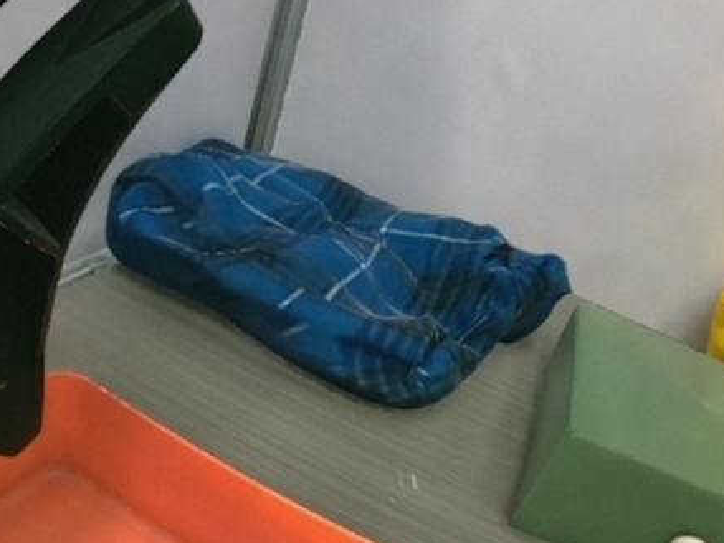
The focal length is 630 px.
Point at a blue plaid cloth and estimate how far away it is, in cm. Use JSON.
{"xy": [313, 248], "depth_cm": 42.6}
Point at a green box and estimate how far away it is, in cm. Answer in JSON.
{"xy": [695, 444], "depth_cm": 28.0}
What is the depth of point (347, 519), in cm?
28.4
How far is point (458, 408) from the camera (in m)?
0.385
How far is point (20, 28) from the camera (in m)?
0.365
